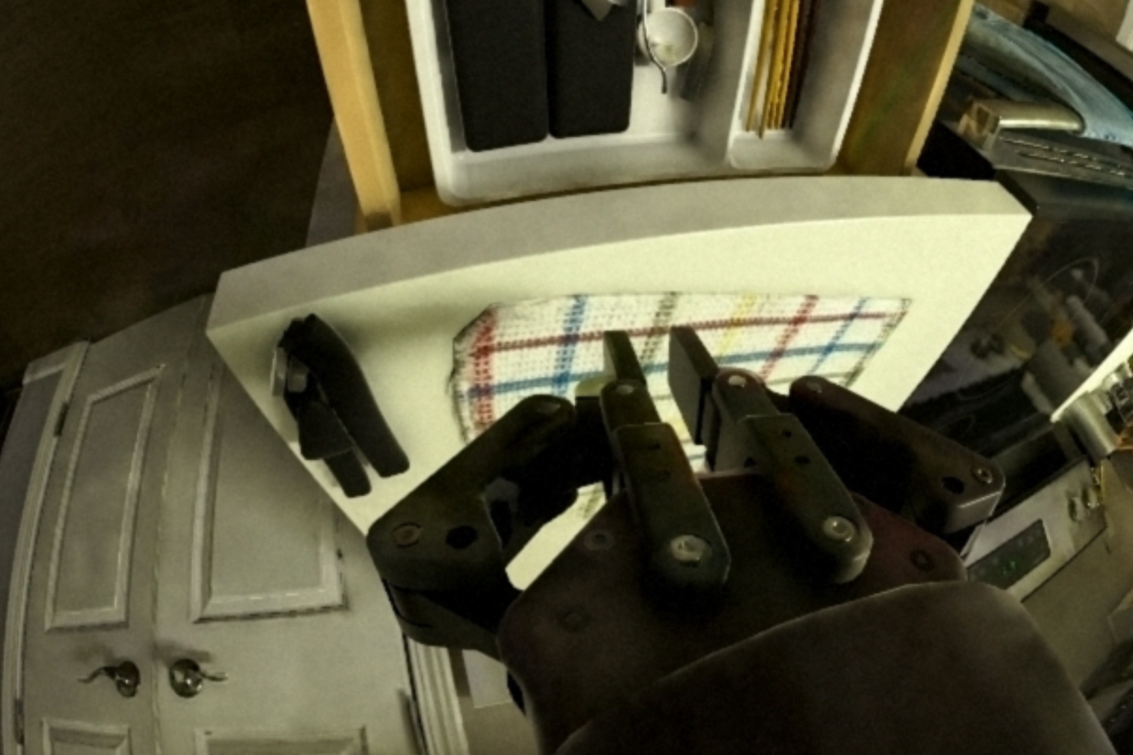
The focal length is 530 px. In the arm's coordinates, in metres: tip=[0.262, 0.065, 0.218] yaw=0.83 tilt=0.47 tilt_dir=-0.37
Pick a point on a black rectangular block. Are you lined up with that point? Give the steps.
Black rectangular block: at (496, 30)
Spot straight below the gripper: (529, 110)
Gap right in the image: about -0.015 m
Gap up in the image: about 0.053 m
Image right, in the arm's axes = (cos(yaw), sin(yaw)) = (cos(0.83), sin(0.83)) = (0.675, 0.738)
Image up, in the arm's axes = (-sin(yaw), cos(yaw)) = (-0.738, 0.675)
Move = gap right * image right + gap up * image up = -0.015 * (0.675, 0.738) + 0.053 * (-0.738, 0.675) = (-0.049, 0.025) m
Goal = tip + move = (0.262, 0.065) + (-0.049, 0.025) = (0.213, 0.090) m
Length of the move = sqrt((-0.049)^2 + 0.025^2) = 0.055 m
Lined up (within 0.02 m)? 0.055 >= 0.02, so no
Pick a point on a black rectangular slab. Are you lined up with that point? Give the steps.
Black rectangular slab: at (598, 49)
Spot straight below the gripper: (529, 110)
Gap right in the image: about 0.043 m
Gap up in the image: about 0.035 m
Image right, in the arm's axes = (cos(yaw), sin(yaw)) = (cos(0.83), sin(0.83)) = (0.675, 0.738)
Image up, in the arm's axes = (-sin(yaw), cos(yaw)) = (-0.738, 0.675)
Move = gap right * image right + gap up * image up = 0.043 * (0.675, 0.738) + 0.035 * (-0.738, 0.675) = (0.003, 0.055) m
Goal = tip + move = (0.262, 0.065) + (0.003, 0.055) = (0.265, 0.120) m
Length of the move = sqrt(0.003^2 + 0.055^2) = 0.055 m
Lined up (within 0.02 m)? 0.055 >= 0.02, so no
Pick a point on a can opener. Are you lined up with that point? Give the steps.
Can opener: at (333, 359)
Spot straight below the gripper: (529, 110)
Gap right in the image: about -0.112 m
Gap up in the image: about -0.020 m
Image right, in the arm's axes = (cos(yaw), sin(yaw)) = (cos(0.83), sin(0.83)) = (0.675, 0.738)
Image up, in the arm's axes = (-sin(yaw), cos(yaw)) = (-0.738, 0.675)
Move = gap right * image right + gap up * image up = -0.112 * (0.675, 0.738) + (-0.020) * (-0.738, 0.675) = (-0.061, -0.096) m
Goal = tip + move = (0.262, 0.065) + (-0.061, -0.096) = (0.201, -0.031) m
Length of the move = sqrt((-0.061)^2 + (-0.096)^2) = 0.114 m
Lined up (within 0.02 m)? 0.114 >= 0.02, so no
